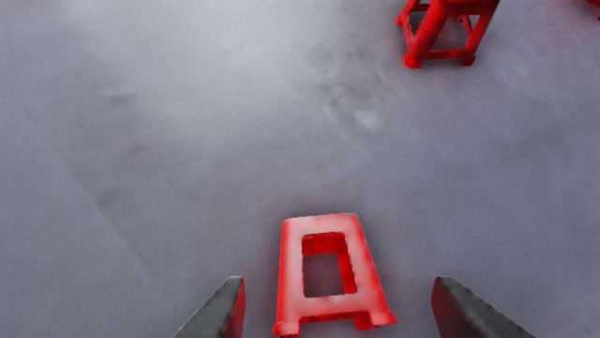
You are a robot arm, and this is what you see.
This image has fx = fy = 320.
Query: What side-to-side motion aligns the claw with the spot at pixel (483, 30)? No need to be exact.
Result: The TCP must translate sideways to align with the spot at pixel (483, 30), by 0.08m right.
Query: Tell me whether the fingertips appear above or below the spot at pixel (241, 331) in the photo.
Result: In the photo, the fingertips are above the spot at pixel (241, 331).
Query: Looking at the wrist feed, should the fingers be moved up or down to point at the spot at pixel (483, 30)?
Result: As shown by the wrist cam, the gripper reaches the spot at pixel (483, 30) in aim by moving up.
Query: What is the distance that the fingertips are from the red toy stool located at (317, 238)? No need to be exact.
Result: The red toy stool located at (317, 238) sits 0.05m from the gripper's fingertips.
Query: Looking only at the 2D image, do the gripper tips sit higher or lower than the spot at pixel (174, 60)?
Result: In the 2D image, the gripper tips appear lower than the spot at pixel (174, 60).
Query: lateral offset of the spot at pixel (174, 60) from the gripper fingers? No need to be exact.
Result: With respect to the gripper tips, the lateral displacement of the spot at pixel (174, 60) is 0.08m left.
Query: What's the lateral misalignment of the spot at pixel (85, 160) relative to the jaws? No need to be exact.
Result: The lateral shift required before the jaws line up with the spot at pixel (85, 160) is 0.12m left.
